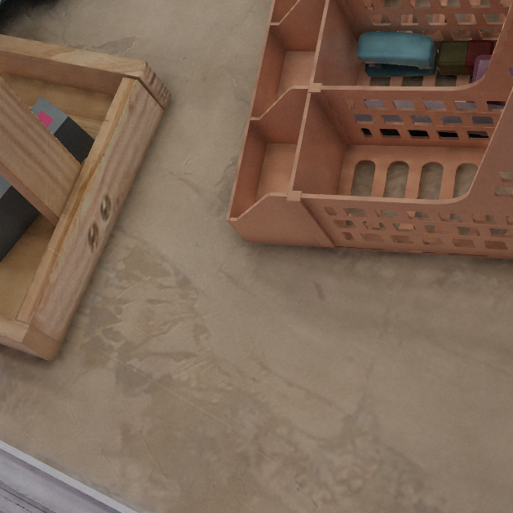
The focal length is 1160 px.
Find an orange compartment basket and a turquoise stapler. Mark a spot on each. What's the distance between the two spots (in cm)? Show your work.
Orange compartment basket: pixel (313, 129), depth ≈ 79.7 cm
Turquoise stapler: pixel (418, 61), depth ≈ 84.2 cm
Offset across the image ≈ 9.6 cm
Depth offset = 84.2 - 79.7 = 4.5 cm
Total distance = sqrt(offset across the image^2 + depth offset^2) = sqrt(9.6^2 + 4.5^2) = 10.6 cm
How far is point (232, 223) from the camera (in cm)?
83.1
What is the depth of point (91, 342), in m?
0.875
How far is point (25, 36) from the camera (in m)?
1.032
